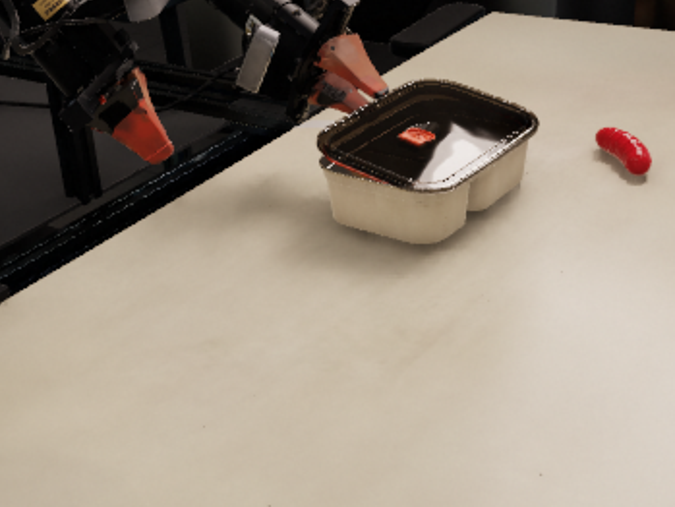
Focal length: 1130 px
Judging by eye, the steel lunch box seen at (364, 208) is 1094 millimetres from the camera.
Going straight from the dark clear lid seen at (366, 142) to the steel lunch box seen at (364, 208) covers 65 millimetres.
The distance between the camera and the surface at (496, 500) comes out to 761 millimetres.
